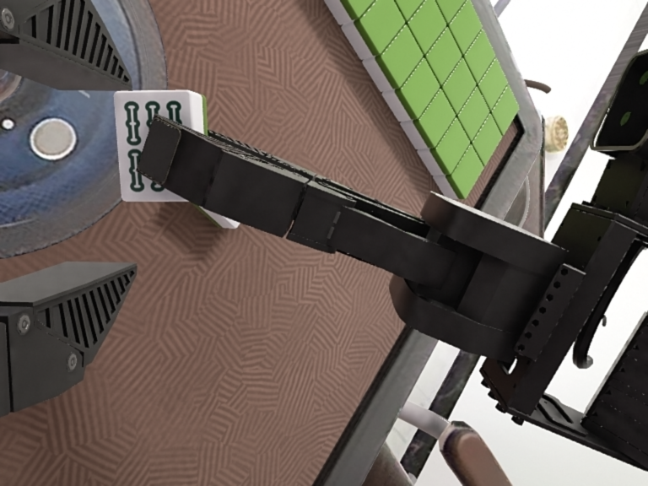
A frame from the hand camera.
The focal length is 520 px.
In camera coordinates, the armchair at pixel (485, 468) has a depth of 787 mm.
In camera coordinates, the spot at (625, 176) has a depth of 226 mm.
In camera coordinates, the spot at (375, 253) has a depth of 219 mm.
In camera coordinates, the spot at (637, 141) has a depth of 247 mm.
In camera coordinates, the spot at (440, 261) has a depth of 219 mm.
